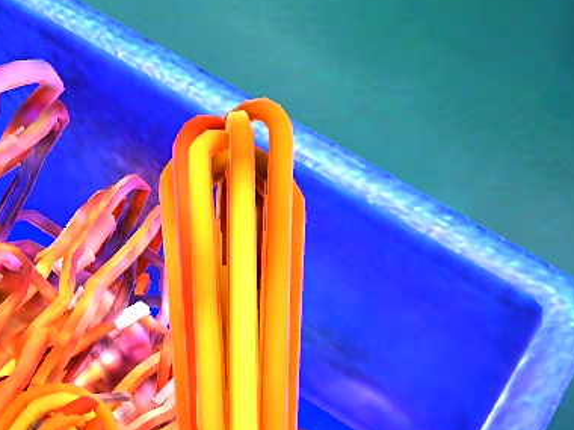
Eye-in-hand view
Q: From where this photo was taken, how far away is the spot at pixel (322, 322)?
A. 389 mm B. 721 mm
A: A
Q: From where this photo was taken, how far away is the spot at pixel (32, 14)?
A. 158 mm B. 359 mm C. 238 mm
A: B
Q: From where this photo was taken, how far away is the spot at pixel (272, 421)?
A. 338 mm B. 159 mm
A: B
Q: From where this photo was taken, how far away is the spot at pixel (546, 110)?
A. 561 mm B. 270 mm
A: A
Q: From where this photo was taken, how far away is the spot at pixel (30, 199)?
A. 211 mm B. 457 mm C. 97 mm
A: B
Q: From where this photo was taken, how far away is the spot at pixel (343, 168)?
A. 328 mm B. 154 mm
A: A
